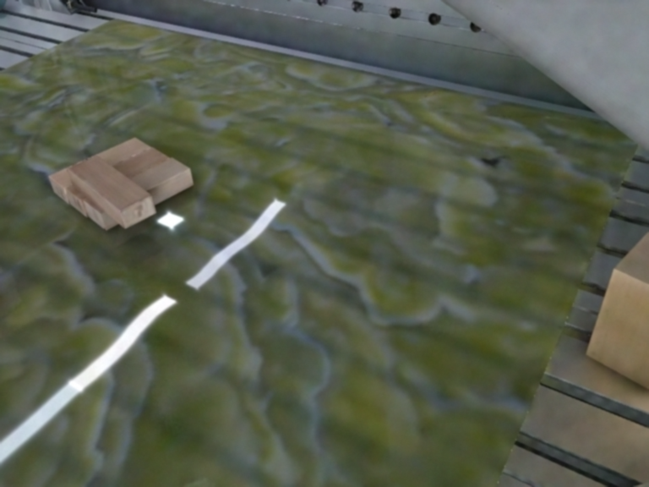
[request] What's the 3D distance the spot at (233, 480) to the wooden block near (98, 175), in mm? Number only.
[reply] 244
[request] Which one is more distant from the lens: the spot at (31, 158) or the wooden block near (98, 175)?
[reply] spot at (31, 158)
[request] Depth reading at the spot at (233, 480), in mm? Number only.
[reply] 288
